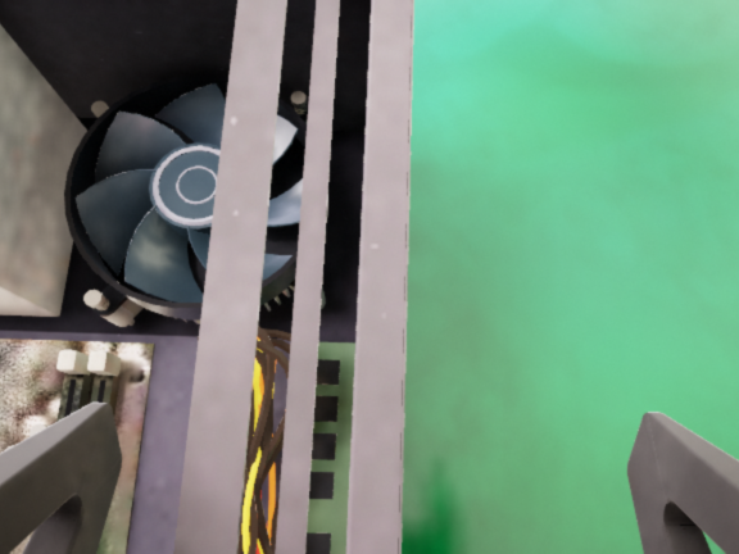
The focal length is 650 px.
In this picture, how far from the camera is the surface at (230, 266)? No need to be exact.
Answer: 12 cm
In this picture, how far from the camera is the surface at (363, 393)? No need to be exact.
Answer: 11 cm
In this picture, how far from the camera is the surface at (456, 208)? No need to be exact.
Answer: 31 cm
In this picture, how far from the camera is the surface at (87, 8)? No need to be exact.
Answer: 23 cm
